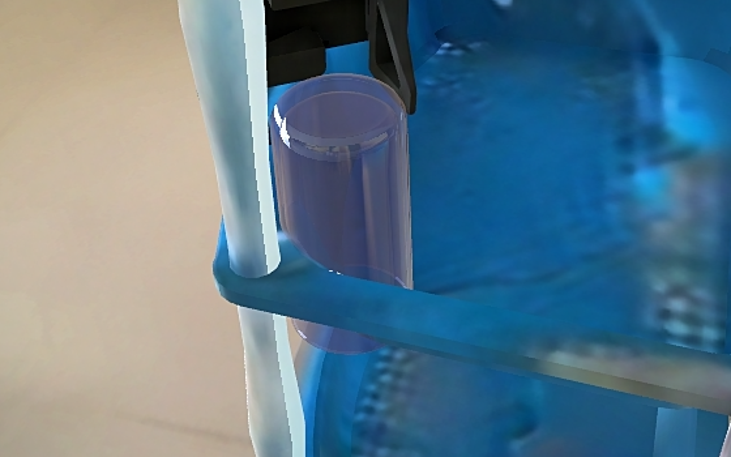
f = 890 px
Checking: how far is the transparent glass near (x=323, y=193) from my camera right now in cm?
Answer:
~40.0 centimetres
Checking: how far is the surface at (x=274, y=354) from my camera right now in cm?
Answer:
~45.6 centimetres
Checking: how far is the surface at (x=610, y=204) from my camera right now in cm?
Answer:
~55.3 centimetres
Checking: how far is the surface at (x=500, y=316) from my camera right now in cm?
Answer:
~39.4 centimetres
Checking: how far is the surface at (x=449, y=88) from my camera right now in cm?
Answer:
~65.5 centimetres
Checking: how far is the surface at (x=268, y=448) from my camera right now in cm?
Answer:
~50.1 centimetres
